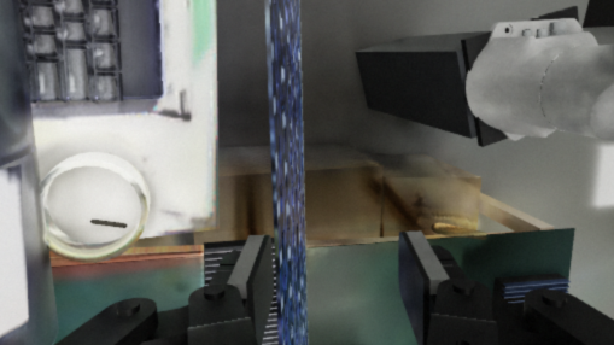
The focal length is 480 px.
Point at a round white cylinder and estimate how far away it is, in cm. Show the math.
Location: (76, 250)
Opposite edges: (89, 152), (103, 261)
Apparent size = √((103 - 89)² + (261 - 152)²) = 110 px
Physical size ≈ 8.6 cm
Depth = focal length × physical size / apparent size = 480 × 8.6 / 110 = 37.5 cm
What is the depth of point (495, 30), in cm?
71.1
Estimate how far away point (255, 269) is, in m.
0.128
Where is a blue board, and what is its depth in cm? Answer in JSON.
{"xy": [292, 265], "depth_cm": 23.0}
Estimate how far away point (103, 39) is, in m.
0.358
